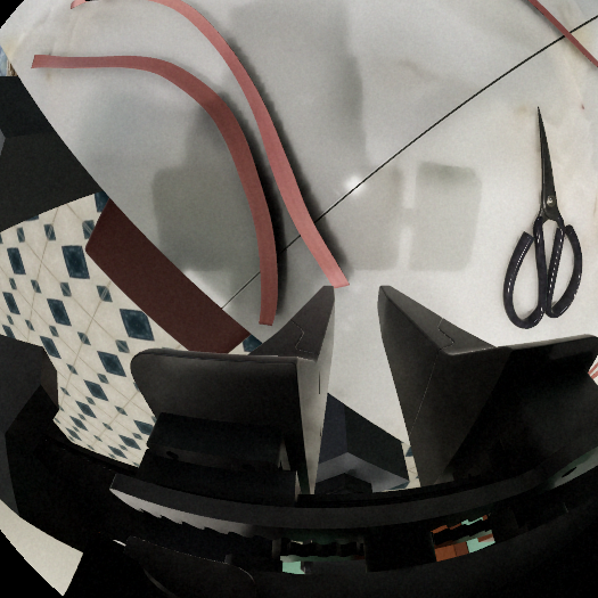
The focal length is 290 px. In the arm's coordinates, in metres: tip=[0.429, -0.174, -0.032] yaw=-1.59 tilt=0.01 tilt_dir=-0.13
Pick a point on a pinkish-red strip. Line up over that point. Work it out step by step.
Pinkish-red strip: pixel (301, 215)
Where the gripper would land: (344, 244)
Error right in the image: about -0.025 m
Error up in the image: about 0.020 m
Image right, in the arm's axes = (cos(yaw), sin(yaw)) = (cos(-1.59), sin(-1.59)) = (-0.019, -1.000)
Image up, in the arm's axes = (-sin(yaw), cos(yaw)) = (1.000, -0.019)
Move = error right * image right + error up * image up = -0.025 * (-0.019, -1.000) + 0.020 * (1.000, -0.019) = (0.020, 0.025) m
New position = tip + move = (0.429, -0.174) + (0.020, 0.025) = (0.449, -0.149) m
Distance to move = sqrt(0.020^2 + 0.025^2) = 0.032 m
Lined up to begin with (within 0.02 m)? 0.032 >= 0.02, so no
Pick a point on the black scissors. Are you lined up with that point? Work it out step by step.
Black scissors: pixel (547, 207)
Where the gripper would land: (344, 244)
Error right in the image: about 0.138 m
Error up in the image: about 0.036 m
Image right, in the arm's axes = (cos(yaw), sin(yaw)) = (cos(-1.59), sin(-1.59)) = (-0.019, -1.000)
Image up, in the arm's axes = (-sin(yaw), cos(yaw)) = (1.000, -0.019)
Move = error right * image right + error up * image up = 0.138 * (-0.019, -1.000) + 0.036 * (1.000, -0.019) = (0.033, -0.139) m
New position = tip + move = (0.429, -0.174) + (0.033, -0.139) = (0.462, -0.313) m
Distance to move = sqrt(0.033^2 + (-0.139)^2) = 0.143 m
Lined up (within 0.02 m)? 0.143 >= 0.02, so no
